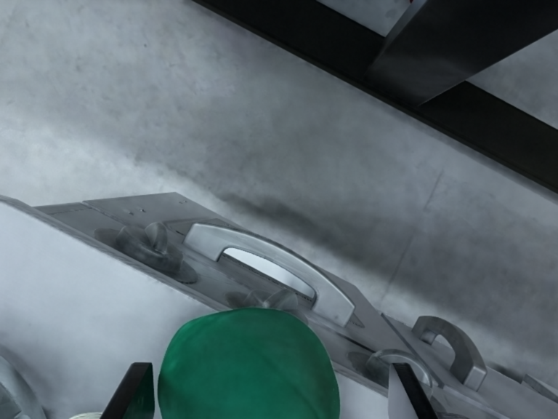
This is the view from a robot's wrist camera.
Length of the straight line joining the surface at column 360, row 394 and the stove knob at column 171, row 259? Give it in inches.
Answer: 4.4 in
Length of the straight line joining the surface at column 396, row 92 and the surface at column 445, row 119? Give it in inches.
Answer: 3.0 in
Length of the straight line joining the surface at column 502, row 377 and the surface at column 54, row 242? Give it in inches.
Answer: 17.2 in
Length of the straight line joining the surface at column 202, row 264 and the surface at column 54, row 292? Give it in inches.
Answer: 4.1 in
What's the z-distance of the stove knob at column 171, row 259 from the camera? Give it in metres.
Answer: 0.244 m
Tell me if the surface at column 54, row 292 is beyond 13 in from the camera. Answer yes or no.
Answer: no
